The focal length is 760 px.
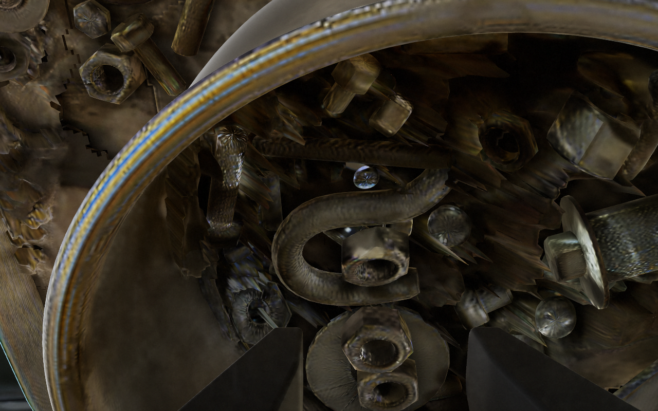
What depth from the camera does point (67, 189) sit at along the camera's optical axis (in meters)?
0.216

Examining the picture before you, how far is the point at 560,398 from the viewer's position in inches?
3.21

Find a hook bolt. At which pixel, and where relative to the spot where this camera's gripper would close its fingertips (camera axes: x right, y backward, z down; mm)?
(372, 213), offset (1, -41, -21)

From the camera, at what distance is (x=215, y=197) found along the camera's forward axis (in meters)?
0.172

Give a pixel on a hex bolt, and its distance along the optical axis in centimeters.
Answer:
[146,51], 19.0 centimeters

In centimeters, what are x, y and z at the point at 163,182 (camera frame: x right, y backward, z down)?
(-3.6, -16.2, -0.5)

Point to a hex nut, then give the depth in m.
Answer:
[117,91], 0.196 m

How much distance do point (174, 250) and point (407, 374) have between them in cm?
6.0

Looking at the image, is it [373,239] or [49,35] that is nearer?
[373,239]

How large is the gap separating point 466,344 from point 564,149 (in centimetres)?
7.5

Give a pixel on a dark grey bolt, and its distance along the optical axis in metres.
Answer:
(613, 238), 0.134 metres

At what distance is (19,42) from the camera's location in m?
0.187

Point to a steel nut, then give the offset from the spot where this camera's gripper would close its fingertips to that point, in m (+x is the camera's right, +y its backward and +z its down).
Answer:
(375, 329), offset (0.002, -0.051, 0.004)

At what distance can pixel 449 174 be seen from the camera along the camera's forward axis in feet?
0.482

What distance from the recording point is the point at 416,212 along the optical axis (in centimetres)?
15.2

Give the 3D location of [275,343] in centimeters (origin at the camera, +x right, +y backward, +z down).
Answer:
(-0.7, -9.9, 1.8)

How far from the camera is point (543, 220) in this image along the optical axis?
0.449 feet

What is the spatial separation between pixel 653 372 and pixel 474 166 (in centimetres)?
5.4

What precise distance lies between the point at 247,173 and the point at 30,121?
8.2 cm

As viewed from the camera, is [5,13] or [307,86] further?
[5,13]

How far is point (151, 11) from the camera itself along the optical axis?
0.192 m

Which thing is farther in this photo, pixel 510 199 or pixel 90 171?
pixel 90 171
